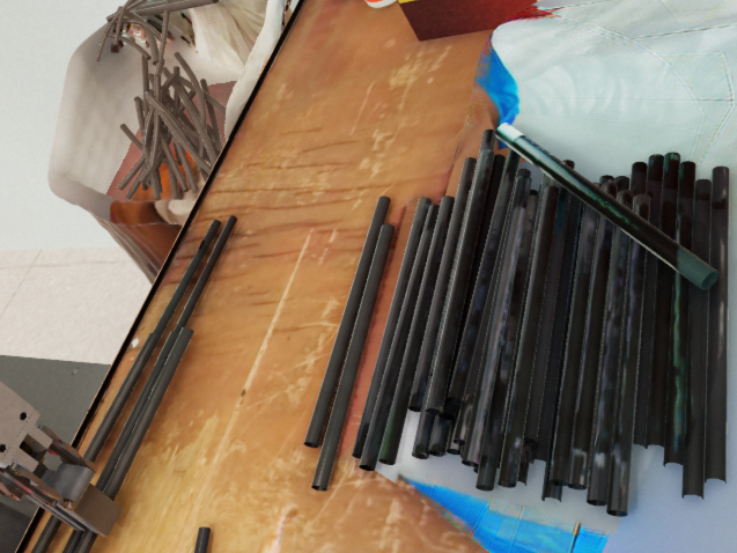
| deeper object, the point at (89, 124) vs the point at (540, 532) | point at (89, 124) |
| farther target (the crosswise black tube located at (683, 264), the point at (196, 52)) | point at (196, 52) |
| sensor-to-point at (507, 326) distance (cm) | 58.4 |
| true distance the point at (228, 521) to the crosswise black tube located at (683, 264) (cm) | 36.2 |
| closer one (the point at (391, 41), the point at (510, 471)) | point at (510, 471) |
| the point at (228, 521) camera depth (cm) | 62.9 |
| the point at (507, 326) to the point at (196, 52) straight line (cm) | 81.0 |
